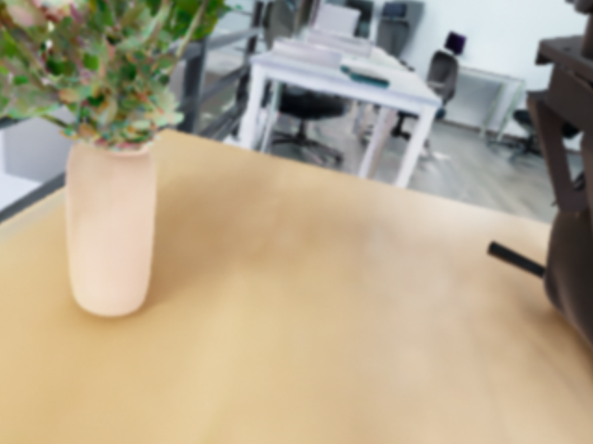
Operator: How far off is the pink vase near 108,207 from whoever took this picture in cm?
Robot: approx. 27.6 centimetres
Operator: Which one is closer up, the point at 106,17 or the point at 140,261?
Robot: the point at 106,17
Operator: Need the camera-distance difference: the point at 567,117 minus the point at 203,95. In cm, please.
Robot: approx. -146.8 centimetres
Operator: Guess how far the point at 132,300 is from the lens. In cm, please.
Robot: approx. 31.4 centimetres
